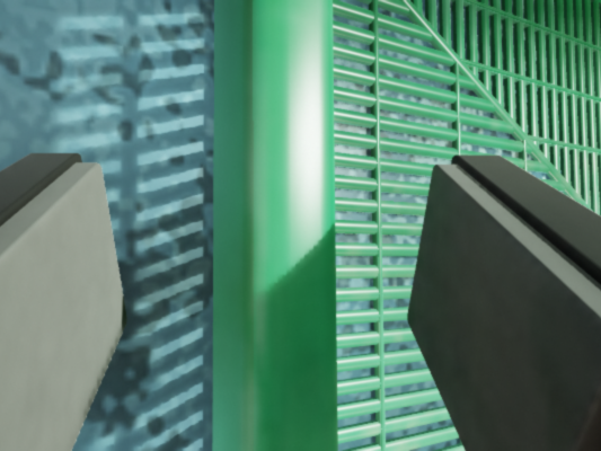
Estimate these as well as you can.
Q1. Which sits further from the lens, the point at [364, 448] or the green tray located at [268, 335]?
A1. It's the point at [364, 448].

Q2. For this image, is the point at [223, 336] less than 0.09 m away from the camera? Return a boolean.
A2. True

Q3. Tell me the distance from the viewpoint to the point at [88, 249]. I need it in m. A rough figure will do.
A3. Maybe 0.05 m.

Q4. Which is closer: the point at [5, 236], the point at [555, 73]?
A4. The closer one is the point at [5, 236].

